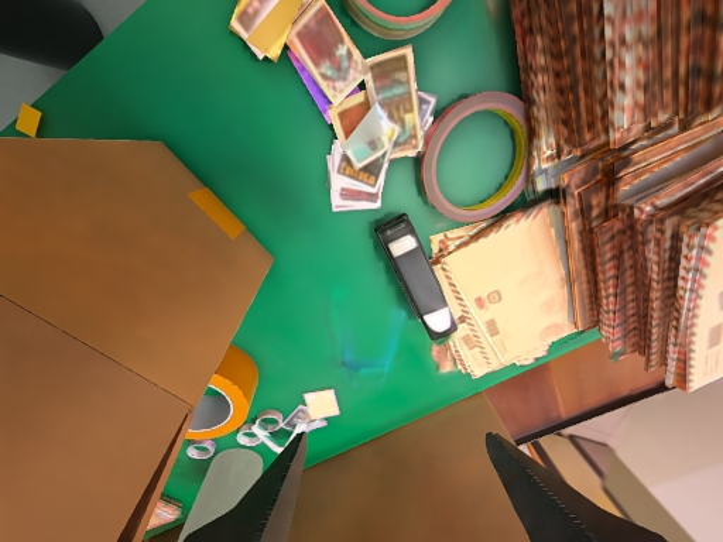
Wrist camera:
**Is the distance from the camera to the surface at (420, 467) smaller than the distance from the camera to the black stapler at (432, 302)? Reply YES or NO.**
NO.

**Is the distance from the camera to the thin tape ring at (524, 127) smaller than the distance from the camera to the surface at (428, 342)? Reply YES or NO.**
YES.

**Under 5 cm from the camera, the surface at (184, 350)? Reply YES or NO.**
NO.

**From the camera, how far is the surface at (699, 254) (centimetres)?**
16.1

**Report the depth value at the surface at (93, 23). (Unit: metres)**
0.481

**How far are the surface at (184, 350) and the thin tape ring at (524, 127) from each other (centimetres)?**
26.9

